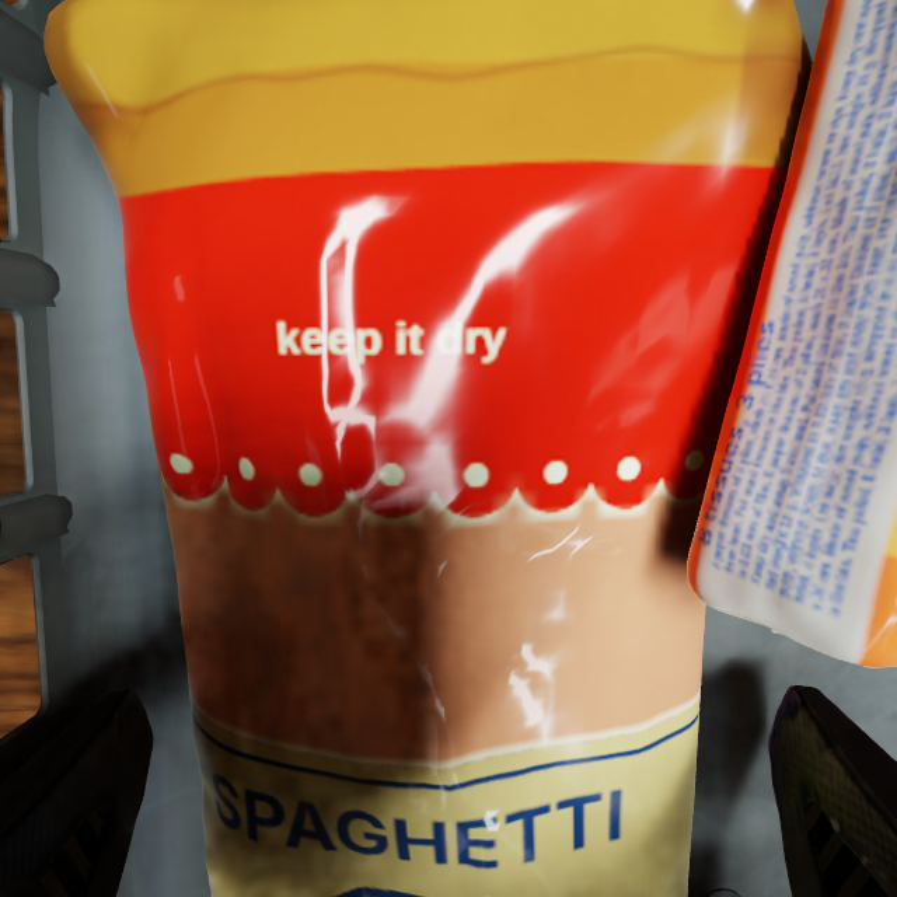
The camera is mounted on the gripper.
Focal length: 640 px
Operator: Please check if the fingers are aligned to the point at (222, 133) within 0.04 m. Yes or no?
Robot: No.
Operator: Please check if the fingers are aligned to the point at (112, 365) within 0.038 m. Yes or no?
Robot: No.
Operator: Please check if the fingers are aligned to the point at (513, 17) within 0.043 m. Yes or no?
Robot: No.
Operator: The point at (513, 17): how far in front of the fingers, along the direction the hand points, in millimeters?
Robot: 23
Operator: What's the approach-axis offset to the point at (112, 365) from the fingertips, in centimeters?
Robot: 3.6
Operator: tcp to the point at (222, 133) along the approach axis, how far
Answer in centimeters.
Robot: 1.4
